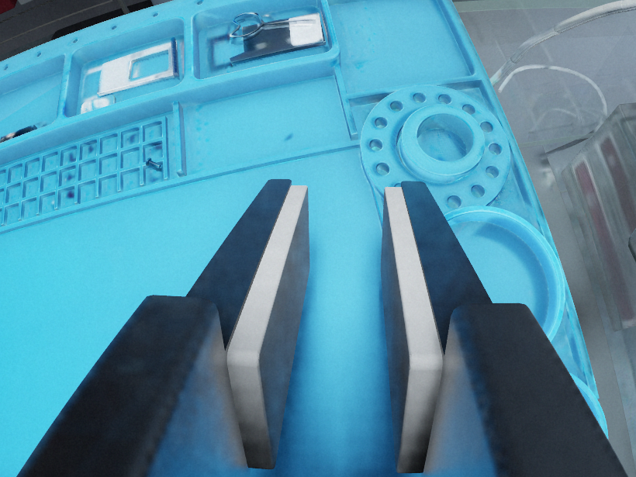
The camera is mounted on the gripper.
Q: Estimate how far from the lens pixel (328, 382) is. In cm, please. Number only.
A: 10.5
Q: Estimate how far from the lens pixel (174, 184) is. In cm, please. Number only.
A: 12.3
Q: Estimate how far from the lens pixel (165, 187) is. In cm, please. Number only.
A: 12.3
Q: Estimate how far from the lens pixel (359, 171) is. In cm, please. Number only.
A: 12.1
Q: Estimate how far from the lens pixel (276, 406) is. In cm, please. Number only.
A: 5.1
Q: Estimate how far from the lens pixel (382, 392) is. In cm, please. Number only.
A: 10.3
